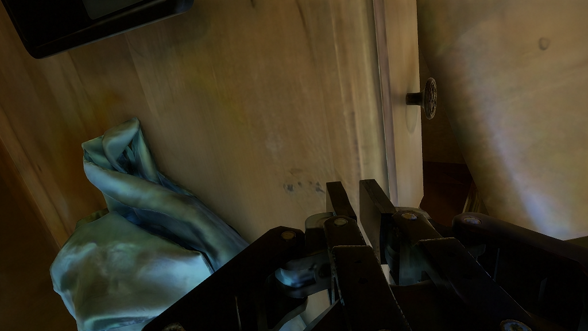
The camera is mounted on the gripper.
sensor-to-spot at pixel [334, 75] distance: 21.4 centimeters
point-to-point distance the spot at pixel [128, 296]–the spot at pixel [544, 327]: 26.4 centimeters
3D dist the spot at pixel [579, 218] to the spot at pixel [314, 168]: 44.5 centimeters
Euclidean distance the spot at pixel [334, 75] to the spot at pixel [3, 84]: 41.9 centimeters
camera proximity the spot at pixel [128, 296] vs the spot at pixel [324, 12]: the spot at pixel [324, 12]
